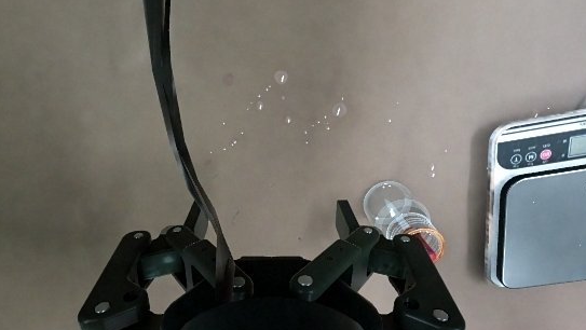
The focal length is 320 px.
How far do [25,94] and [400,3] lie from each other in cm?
40.4

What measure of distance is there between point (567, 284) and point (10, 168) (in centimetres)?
70.6

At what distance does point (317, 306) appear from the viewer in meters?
0.089

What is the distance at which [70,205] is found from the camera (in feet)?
1.211

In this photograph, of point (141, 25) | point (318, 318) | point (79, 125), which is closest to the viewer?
point (318, 318)

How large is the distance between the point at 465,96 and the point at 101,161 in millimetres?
409

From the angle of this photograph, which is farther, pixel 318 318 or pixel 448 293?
pixel 448 293

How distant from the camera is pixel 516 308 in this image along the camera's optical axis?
1.443 ft

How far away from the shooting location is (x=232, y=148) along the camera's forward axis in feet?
1.164

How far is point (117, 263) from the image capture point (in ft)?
0.437

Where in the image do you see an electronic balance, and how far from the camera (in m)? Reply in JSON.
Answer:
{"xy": [543, 203], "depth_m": 0.354}

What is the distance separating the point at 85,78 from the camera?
0.324 meters

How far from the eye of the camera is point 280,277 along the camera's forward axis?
135 millimetres

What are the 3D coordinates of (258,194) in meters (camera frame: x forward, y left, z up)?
(0.374, 0.043, -0.036)

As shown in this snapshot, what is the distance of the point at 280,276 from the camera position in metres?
0.135

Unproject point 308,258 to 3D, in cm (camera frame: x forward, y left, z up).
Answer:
(40.4, -1.7, -12.0)

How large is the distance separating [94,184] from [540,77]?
50.4cm

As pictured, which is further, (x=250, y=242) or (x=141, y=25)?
(x=250, y=242)
